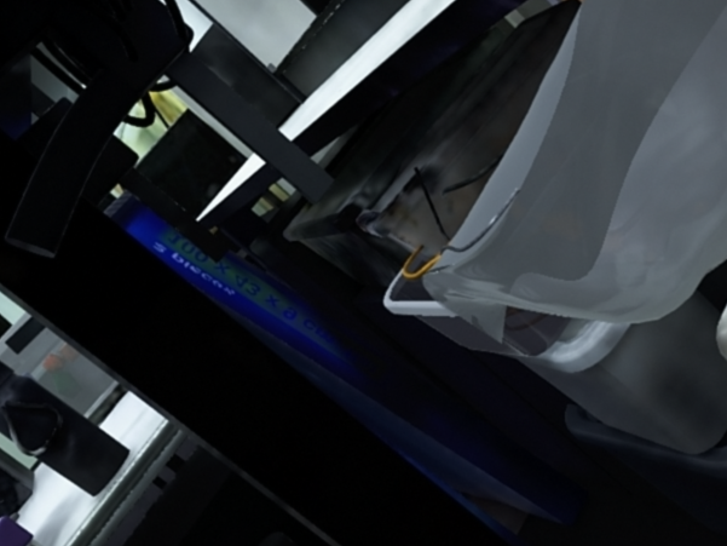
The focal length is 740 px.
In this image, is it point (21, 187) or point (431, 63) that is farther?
point (431, 63)

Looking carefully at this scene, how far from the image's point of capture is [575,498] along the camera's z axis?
1.43 metres

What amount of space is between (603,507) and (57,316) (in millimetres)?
1205

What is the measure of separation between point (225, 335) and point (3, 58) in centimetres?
21.0

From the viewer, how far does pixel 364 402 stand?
4.540ft

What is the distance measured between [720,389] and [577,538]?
638mm

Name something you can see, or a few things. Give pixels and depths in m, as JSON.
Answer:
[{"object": "translucent bag", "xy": [651, 62], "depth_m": 0.413}]

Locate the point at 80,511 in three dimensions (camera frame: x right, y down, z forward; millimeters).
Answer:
(-414, 347, 1095)

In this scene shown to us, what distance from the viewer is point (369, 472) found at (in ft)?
1.66

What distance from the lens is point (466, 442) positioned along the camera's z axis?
1364mm

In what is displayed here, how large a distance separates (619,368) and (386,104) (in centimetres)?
88.8

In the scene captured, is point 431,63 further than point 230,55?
No

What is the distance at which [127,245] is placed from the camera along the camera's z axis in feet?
1.51

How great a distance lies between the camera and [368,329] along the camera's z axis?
1523mm

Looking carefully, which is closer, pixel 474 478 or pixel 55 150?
pixel 55 150

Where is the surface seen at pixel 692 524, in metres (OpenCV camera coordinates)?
(0.519, 0.396, 1.217)

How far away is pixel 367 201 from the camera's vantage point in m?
1.10

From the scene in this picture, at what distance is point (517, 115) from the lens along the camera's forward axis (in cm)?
102.0
